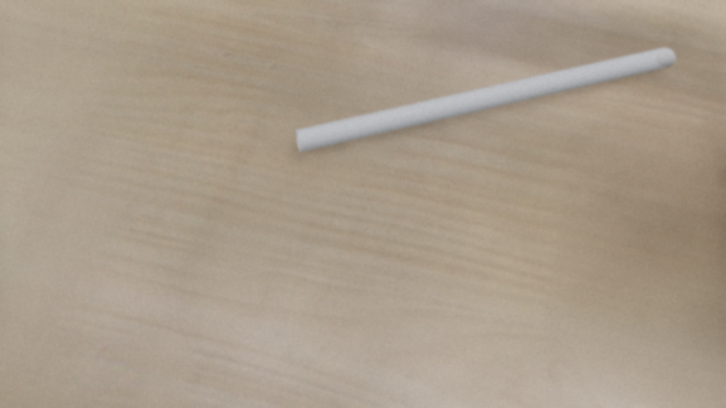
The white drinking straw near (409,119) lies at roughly 0.328 m from the camera.
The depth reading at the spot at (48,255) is 0.293 m.
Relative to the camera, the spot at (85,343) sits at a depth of 0.272 m.
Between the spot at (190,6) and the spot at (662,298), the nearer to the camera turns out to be the spot at (662,298).
